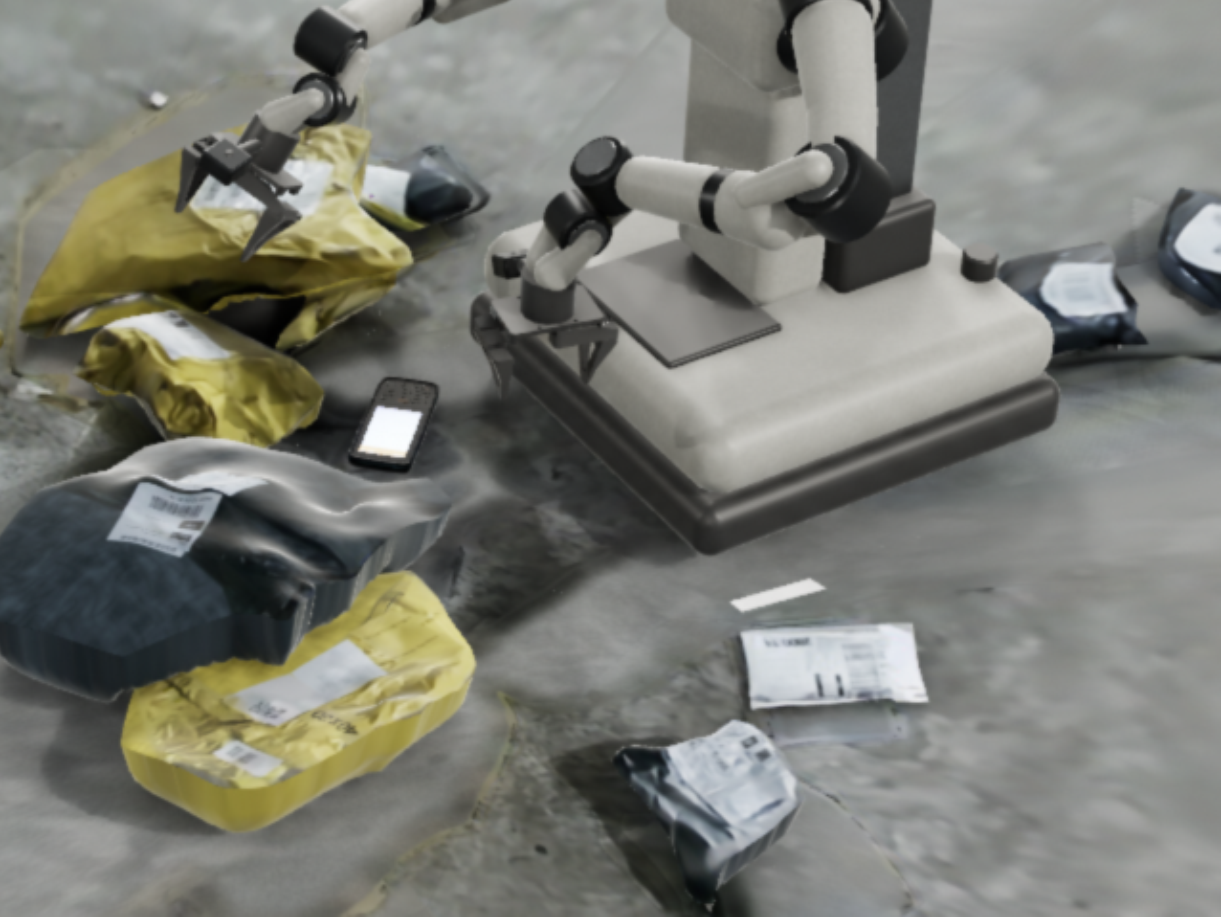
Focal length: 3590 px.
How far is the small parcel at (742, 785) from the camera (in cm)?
361.5
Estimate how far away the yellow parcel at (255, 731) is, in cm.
373.2
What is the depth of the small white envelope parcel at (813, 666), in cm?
371.7
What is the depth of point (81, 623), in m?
3.542
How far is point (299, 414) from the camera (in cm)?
397.9
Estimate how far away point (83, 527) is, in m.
3.628
